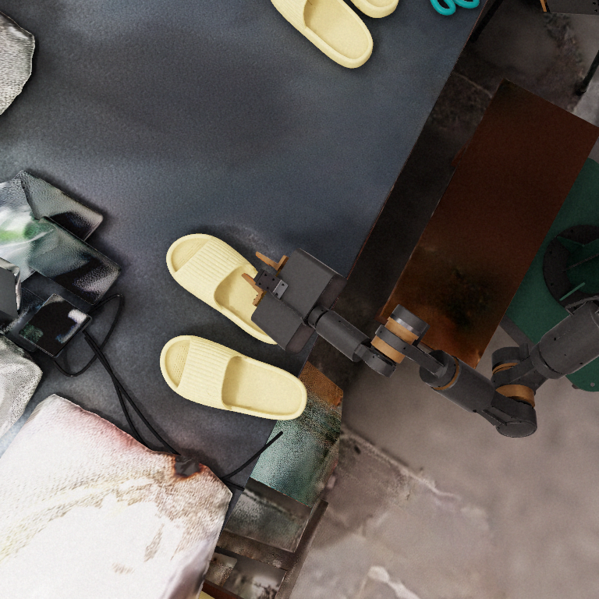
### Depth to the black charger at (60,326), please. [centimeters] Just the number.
108.5

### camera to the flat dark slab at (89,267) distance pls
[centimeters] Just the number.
111.6

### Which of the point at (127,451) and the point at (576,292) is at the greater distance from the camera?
point at (576,292)

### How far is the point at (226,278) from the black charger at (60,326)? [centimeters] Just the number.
28.3

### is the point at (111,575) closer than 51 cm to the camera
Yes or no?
no

